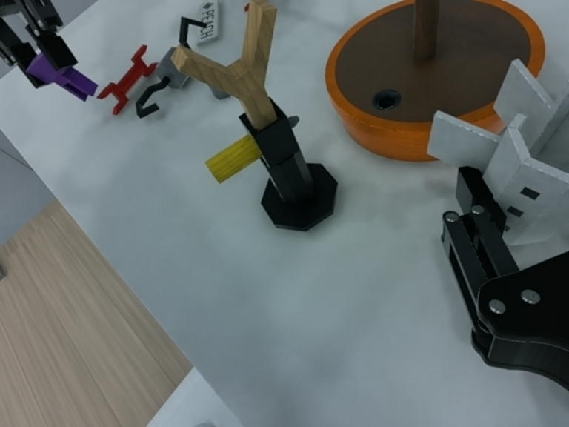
Prompt: Which one is more distant from the lens: the clip @ (x=75, y=86) or the surface at (x=530, y=246)?
Response: clip @ (x=75, y=86)

Prompt: Which one is more distant from the lens: the spreader @ (x=114, y=88) or the yellow peg @ (x=221, y=169)?
Response: spreader

Prompt: Which one is more distant from the lens: the forked branch prop @ (x=256, y=103) or the big weight @ (x=163, y=68)?
Response: big weight

Prompt: Which one is more distant from the lens: the surface at (x=209, y=35) or the surface at (x=343, y=31)?
Response: surface at (x=209, y=35)

Prompt: Which one is more distant from the lens: the surface at (x=278, y=102) or the surface at (x=487, y=211)?
Response: surface at (x=278, y=102)

Prompt: Which one is more distant from the lens: the surface at (x=44, y=316) or the surface at (x=238, y=351)?
Response: surface at (x=44, y=316)

